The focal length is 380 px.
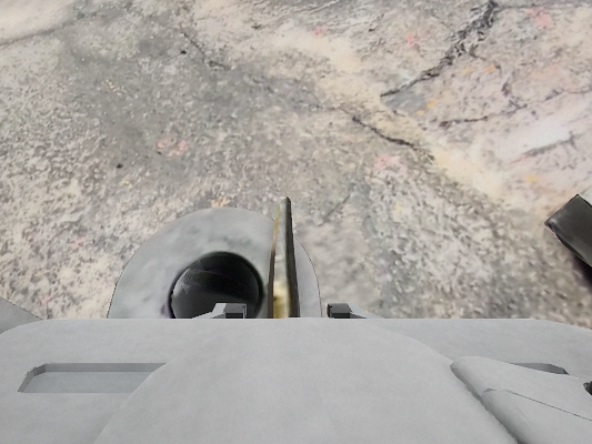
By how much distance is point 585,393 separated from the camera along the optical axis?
6.4 centimetres

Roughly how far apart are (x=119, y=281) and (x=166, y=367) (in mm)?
221

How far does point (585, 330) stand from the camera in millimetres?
131

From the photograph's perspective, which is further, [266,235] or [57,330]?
[266,235]

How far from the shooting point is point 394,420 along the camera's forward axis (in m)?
0.039

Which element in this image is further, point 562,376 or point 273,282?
point 273,282

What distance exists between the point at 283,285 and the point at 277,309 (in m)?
0.017

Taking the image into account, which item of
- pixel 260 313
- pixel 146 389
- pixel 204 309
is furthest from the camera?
pixel 204 309

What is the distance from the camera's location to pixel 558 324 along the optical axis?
0.449 ft

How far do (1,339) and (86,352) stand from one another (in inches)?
1.33

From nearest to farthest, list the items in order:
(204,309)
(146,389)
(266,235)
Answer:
(146,389) → (266,235) → (204,309)

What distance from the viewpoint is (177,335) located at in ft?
0.404

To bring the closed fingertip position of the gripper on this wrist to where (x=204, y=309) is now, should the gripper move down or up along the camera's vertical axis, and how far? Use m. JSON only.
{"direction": "down", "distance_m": 0.028}

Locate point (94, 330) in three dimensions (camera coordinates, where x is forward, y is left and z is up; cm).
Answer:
(12.6, 6.8, -3.7)

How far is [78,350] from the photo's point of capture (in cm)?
11.1

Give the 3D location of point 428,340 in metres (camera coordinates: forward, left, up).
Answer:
(0.124, -0.042, -0.038)

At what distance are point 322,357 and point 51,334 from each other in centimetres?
11.1

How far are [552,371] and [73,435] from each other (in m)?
0.121

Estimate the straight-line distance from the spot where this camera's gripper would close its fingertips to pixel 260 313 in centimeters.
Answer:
6.0

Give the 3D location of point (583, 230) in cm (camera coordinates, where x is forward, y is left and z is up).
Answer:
(61.0, -43.5, -1.4)

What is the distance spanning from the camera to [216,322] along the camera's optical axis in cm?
13.5

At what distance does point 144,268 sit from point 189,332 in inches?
6.23

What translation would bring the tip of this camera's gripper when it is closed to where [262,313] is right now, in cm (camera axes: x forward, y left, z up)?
(5.6, 1.7, -1.2)

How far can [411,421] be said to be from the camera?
0.040 meters

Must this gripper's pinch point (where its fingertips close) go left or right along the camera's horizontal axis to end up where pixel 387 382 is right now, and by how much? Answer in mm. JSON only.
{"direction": "right", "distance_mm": 16}

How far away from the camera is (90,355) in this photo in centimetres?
10.8

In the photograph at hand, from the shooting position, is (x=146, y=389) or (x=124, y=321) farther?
(x=124, y=321)
